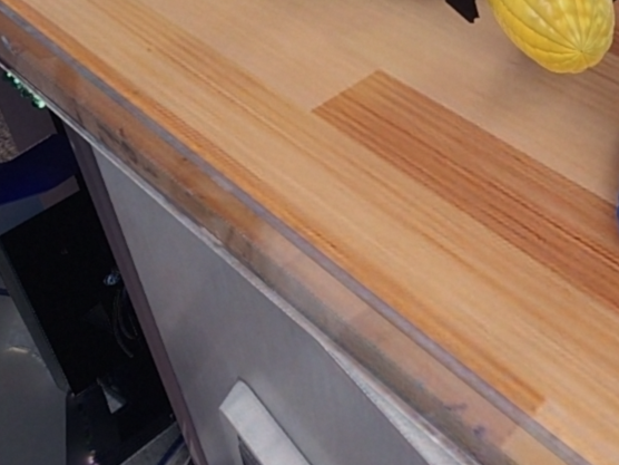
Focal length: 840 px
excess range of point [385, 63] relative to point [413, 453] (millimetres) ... 81
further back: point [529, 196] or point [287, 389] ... point [287, 389]
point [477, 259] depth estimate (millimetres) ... 213
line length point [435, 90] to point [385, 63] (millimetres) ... 22
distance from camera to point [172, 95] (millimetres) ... 272
